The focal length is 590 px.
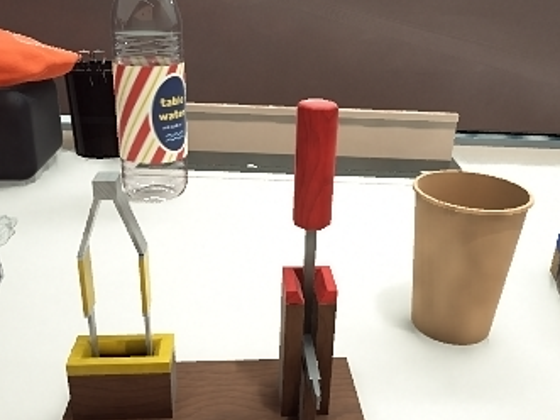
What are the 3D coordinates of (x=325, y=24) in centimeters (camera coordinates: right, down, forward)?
(5.8, -23.5, 74.5)

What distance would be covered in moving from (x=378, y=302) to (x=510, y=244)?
0.108 metres

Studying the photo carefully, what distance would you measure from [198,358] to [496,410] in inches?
6.66

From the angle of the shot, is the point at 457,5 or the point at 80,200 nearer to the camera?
the point at 80,200

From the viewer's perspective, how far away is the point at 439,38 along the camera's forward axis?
0.747 metres

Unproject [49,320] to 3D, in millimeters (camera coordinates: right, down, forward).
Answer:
(-148, 71, 379)

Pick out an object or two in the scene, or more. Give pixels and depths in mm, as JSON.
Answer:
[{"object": "brown paper cup", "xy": [454, 295], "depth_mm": 348}, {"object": "clear water bottle", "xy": [146, 105], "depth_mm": 524}]

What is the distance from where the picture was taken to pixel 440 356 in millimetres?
354

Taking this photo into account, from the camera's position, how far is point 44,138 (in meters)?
0.631

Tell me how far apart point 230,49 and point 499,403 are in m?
0.573

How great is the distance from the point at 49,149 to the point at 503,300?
49.0 centimetres

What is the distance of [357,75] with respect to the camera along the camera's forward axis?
768 mm

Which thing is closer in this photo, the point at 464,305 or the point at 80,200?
the point at 464,305

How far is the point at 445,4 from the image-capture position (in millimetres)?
731

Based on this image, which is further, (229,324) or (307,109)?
(229,324)

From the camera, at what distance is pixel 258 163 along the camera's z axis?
755 mm

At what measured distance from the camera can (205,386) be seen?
0.314 m

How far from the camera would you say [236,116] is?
72.3 centimetres
